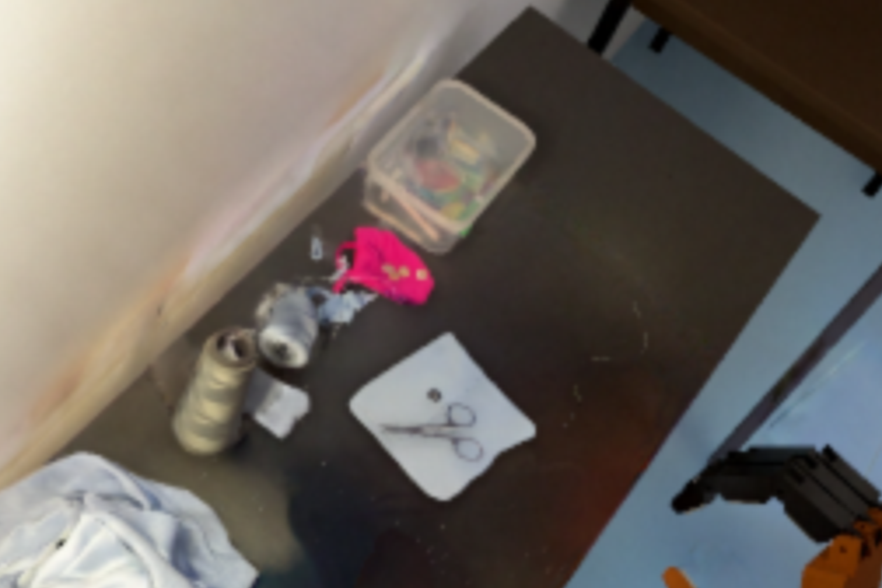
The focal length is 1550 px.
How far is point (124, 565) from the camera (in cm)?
111.7
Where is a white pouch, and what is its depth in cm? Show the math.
Pixel: (428, 386)
Opposite edges: (396, 366), (486, 466)
Apparent span = √((486 − 396)² + (466 − 366)²) = 135 px
True span ≈ 12.0 cm
Distance from the camera = focal length × true span / apparent span = 1550 × 12.0 / 135 = 137.8 cm
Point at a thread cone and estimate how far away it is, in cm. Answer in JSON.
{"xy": [222, 369], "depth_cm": 117.3}
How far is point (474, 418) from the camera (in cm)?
136.7
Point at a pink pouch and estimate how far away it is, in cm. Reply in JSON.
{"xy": [365, 257], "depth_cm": 141.5}
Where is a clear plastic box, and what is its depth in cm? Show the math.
Pixel: (425, 236)
Opposite edges: (360, 190), (450, 245)
Apparent span = √((450 − 360)² + (245 − 190)²) = 105 px
True span ≈ 9.9 cm
Distance from the camera = focal length × true span / apparent span = 1550 × 9.9 / 105 = 146.1 cm
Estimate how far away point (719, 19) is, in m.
2.034
